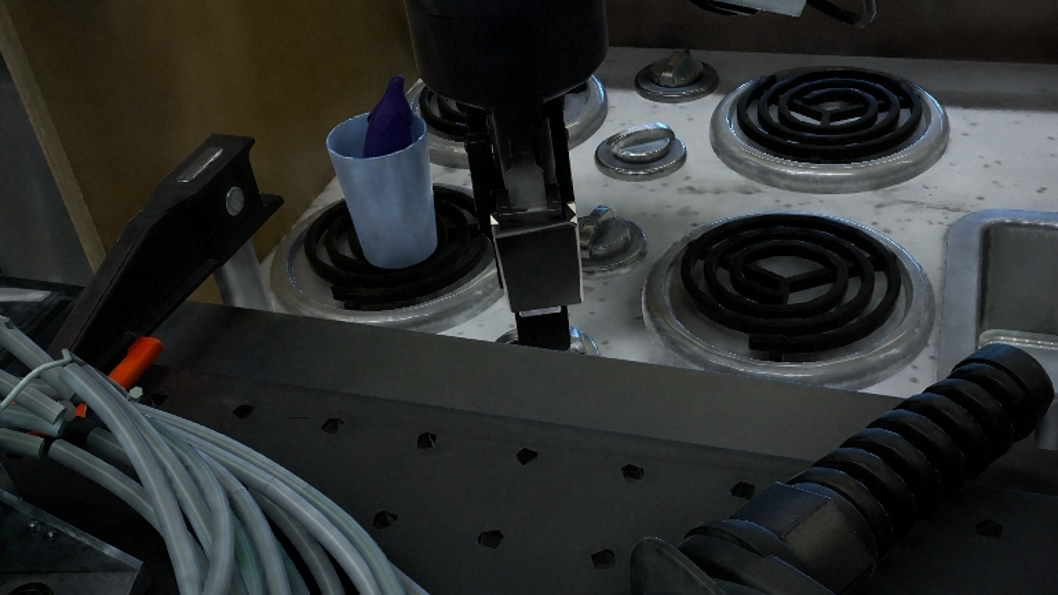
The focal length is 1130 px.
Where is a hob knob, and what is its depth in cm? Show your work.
Pixel: (657, 145)
Opposite edges: (606, 143), (669, 143)
Apparent size = 669 - 606 = 63 px
True size: about 3.6 cm
Distance = focal length * true size / apparent size = 1130 * 3.6 / 63 = 64.6 cm
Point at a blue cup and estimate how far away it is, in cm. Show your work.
Pixel: (400, 205)
Opposite edges: (343, 194), (432, 186)
Apparent size = sqrt((432 - 343)^2 + (194 - 186)^2) = 89 px
True size: about 4.3 cm
Distance = focal length * true size / apparent size = 1130 * 4.3 / 89 = 54.6 cm
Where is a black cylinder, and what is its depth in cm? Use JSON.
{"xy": [821, 541], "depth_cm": 19.7}
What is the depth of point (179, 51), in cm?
53.1
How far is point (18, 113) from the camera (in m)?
0.470
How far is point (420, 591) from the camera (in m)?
0.226
